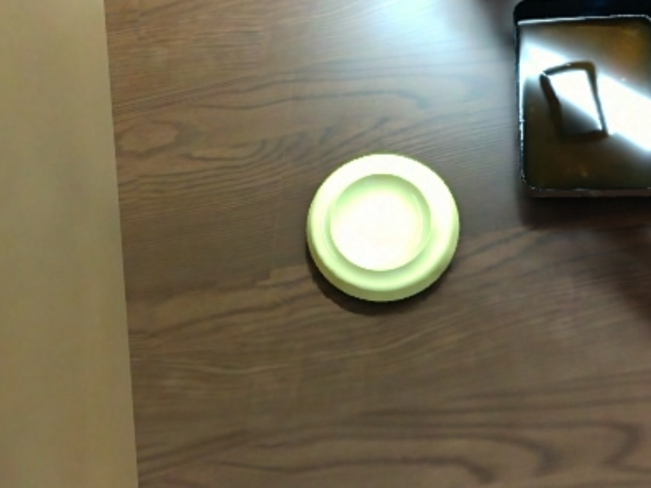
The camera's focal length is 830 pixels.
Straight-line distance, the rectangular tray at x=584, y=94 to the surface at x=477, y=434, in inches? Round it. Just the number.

17

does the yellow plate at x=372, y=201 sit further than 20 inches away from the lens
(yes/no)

yes

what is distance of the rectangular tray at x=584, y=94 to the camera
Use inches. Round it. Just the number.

41

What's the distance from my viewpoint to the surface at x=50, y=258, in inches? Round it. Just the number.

31

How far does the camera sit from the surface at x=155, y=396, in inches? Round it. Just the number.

39

